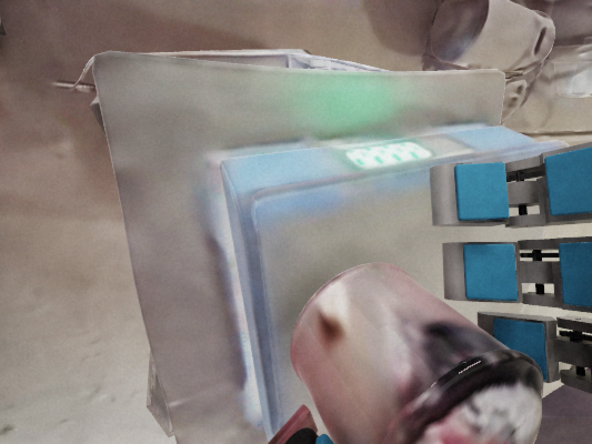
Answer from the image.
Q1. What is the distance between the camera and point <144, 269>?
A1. 20.0cm

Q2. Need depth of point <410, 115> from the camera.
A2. 22.2cm

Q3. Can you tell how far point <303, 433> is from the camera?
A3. 10.4cm

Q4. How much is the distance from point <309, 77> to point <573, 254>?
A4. 15.7cm

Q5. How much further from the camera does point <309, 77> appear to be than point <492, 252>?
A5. 6.8cm

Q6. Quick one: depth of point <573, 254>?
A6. 10.4cm

